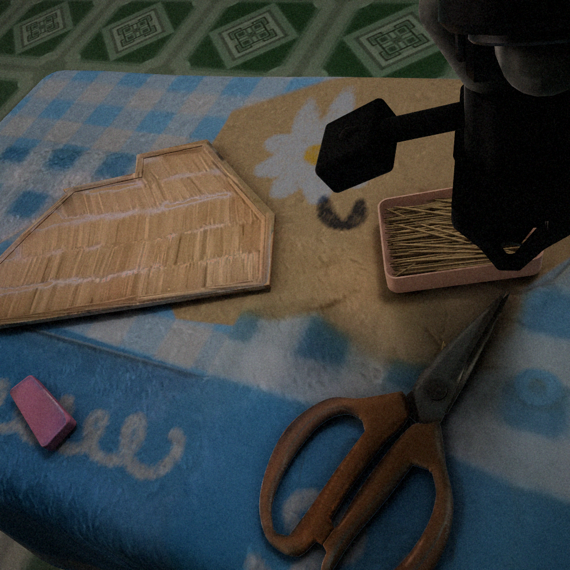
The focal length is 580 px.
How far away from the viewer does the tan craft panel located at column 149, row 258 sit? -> about 0.513 metres
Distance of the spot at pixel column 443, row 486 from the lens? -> about 0.341 metres
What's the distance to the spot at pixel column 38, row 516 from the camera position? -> about 0.424 metres
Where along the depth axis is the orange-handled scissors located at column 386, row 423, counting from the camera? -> about 0.370 metres
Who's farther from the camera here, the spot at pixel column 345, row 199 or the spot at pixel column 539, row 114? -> the spot at pixel column 345, row 199
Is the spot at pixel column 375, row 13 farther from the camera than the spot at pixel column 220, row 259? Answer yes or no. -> yes
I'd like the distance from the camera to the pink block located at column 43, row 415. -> about 0.442 metres
